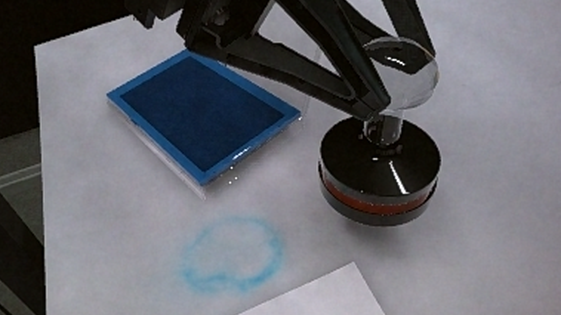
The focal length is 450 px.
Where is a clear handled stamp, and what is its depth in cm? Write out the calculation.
Position in the image: (355, 173)
Endpoints: (357, 208), (427, 51)
Apparent size = √((427 - 357)² + (208 - 51)²) = 172 px
Actual size ≈ 7.3 cm
Depth = focal length · actual size / apparent size = 450 · 7.3 / 172 = 19.1 cm
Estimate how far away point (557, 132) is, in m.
0.266
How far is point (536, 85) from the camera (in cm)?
29.7
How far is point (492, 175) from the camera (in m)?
0.253
